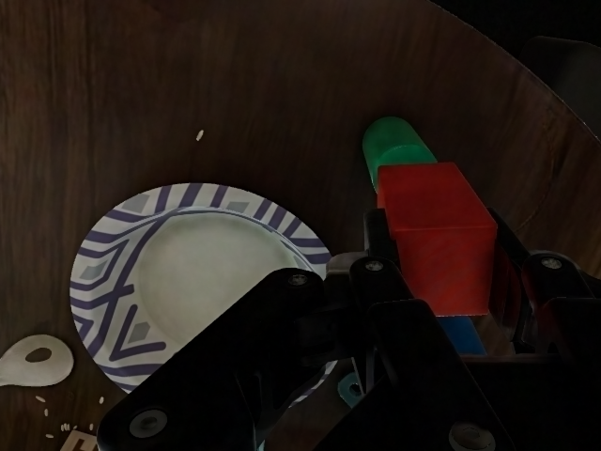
Question: Let me know the depth of the off-white spoon at (45, 372). [centimeters]
Answer: 35 cm

Question: Could you check which is nearer to the camera, point (580, 286) or point (250, 197)?
Answer: point (580, 286)

Question: Which one is less deep in the scene, point (501, 164) or point (463, 6)?
Answer: point (501, 164)

